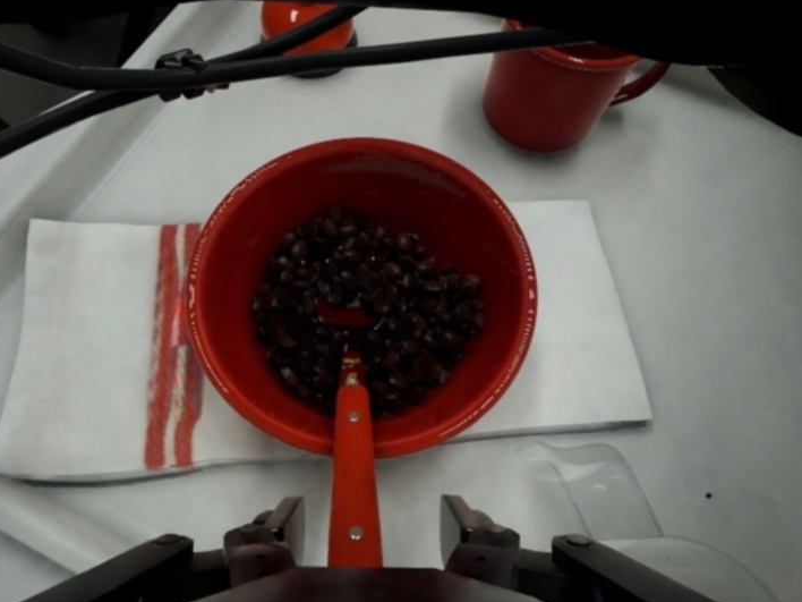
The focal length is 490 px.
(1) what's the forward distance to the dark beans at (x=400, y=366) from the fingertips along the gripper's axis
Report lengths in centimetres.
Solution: around 8.5 centimetres
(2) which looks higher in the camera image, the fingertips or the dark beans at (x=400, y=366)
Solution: the dark beans at (x=400, y=366)
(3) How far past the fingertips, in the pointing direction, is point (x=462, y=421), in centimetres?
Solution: around 3.4 centimetres
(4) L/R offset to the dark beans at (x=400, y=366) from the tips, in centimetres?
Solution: right 1.4 centimetres
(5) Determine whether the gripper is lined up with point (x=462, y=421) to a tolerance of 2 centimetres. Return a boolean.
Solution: false
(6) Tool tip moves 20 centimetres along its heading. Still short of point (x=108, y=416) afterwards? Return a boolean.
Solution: false
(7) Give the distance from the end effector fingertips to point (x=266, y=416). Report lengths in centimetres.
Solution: around 6.5 centimetres
